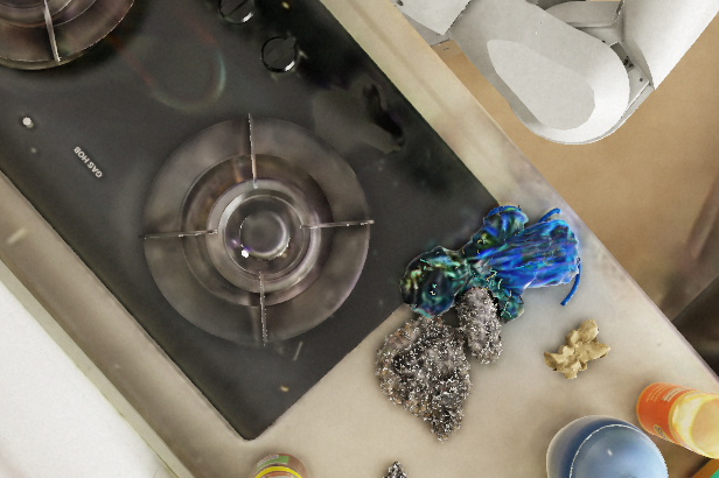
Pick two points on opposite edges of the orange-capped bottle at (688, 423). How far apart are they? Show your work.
Real span ≈ 6.3 cm
Edges: (683, 446), (697, 389)
Apparent span = √((697 − 683)² + (446 − 389)²) = 59 px
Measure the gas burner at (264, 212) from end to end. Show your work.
Real span ≈ 25.2 cm
Edges: (205, 331), (306, 128)
Apparent span = √((306 − 205)² + (331 − 128)²) = 227 px
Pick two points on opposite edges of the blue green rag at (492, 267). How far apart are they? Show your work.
Real span ≈ 21.8 cm
Edges: (401, 295), (578, 242)
Apparent span = √((578 − 401)² + (295 − 242)²) = 185 px
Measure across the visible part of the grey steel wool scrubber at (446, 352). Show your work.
Real span ≈ 16.2 cm
Edges: (403, 407), (490, 298)
Apparent span = √((490 − 403)² + (407 − 298)²) = 139 px
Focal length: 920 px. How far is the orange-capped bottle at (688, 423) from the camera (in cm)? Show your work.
Distance from the camera = focal length × real span / apparent span = 920 × 6.3 / 59 = 98.2 cm
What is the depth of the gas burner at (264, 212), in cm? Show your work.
Distance from the camera = focal length × real span / apparent span = 920 × 25.2 / 227 = 102.1 cm
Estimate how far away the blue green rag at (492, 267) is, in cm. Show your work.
Distance from the camera = focal length × real span / apparent span = 920 × 21.8 / 185 = 108.4 cm
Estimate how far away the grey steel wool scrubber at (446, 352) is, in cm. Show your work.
Distance from the camera = focal length × real span / apparent span = 920 × 16.2 / 139 = 107.2 cm
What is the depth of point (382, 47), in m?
1.10
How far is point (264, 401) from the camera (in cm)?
105.1
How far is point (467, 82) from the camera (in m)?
1.89
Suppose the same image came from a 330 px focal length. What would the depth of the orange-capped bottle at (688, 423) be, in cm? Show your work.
Distance from the camera = focal length × real span / apparent span = 330 × 6.3 / 59 = 35.2 cm
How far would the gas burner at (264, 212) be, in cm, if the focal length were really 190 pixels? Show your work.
Distance from the camera = focal length × real span / apparent span = 190 × 25.2 / 227 = 21.1 cm
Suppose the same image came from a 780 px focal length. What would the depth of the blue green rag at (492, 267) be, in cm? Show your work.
Distance from the camera = focal length × real span / apparent span = 780 × 21.8 / 185 = 91.9 cm
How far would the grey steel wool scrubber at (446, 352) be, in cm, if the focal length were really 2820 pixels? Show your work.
Distance from the camera = focal length × real span / apparent span = 2820 × 16.2 / 139 = 328.7 cm
